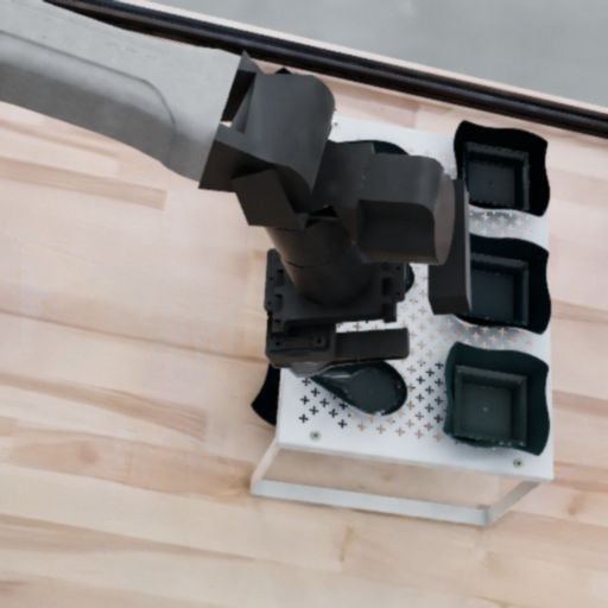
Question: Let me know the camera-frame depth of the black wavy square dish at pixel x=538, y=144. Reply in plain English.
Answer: Looks like 43.2 inches.

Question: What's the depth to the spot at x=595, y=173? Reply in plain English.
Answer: Roughly 52.3 inches.

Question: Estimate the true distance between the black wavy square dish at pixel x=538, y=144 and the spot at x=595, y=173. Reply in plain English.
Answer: Roughly 10.0 inches.

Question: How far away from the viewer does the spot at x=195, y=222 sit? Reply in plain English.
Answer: 47.3 inches.

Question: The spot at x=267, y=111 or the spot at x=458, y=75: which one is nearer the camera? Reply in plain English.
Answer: The spot at x=267, y=111 is closer to the camera.

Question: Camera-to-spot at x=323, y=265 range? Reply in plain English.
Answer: Somewhere near 31.3 inches.

